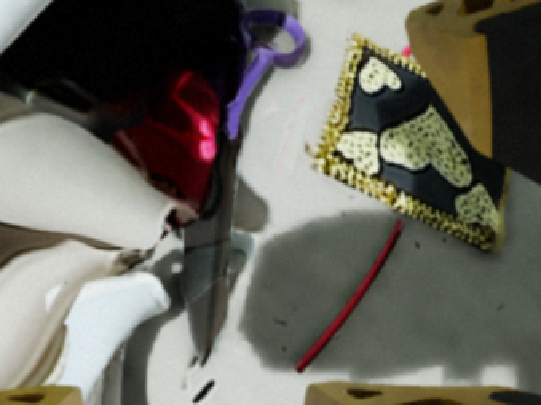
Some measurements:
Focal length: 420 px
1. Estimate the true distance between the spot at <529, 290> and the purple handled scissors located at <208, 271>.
18.6 cm.
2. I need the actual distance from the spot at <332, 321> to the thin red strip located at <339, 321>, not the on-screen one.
0.3 cm.
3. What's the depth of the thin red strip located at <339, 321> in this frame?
18.3 cm.
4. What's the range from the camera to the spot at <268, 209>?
19.5 cm.
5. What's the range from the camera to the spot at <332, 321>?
18.5 cm.
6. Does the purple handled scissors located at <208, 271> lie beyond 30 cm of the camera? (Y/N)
N.
